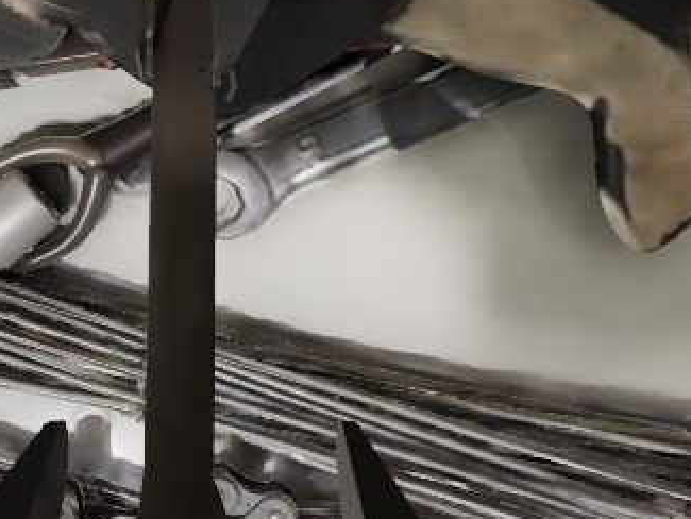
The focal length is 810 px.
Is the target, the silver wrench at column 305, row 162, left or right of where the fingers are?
For the silver wrench at column 305, row 162, it's right.
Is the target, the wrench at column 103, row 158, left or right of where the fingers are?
For the wrench at column 103, row 158, it's left.
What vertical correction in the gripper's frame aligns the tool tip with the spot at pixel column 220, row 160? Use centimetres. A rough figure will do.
The gripper's vertical error to the spot at pixel column 220, row 160, expressed in its own frame, is 2 centimetres down.
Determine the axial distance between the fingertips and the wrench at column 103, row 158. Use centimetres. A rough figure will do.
Around 11 centimetres to go.
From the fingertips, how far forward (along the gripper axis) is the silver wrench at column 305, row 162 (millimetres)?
About 117 millimetres, forward only.
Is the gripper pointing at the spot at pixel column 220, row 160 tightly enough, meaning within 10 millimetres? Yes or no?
No
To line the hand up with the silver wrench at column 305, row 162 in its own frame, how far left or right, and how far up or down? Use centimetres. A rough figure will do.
The alignment correction needed for the silver wrench at column 305, row 162 in gripper coordinates is 2 centimetres to the right and 2 centimetres down.
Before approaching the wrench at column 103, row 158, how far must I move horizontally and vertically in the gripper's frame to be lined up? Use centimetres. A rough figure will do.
Shift 3 centimetres to the left and 2 centimetres down.
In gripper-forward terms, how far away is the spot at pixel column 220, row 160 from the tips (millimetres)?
Roughly 118 millimetres ahead of the tips.
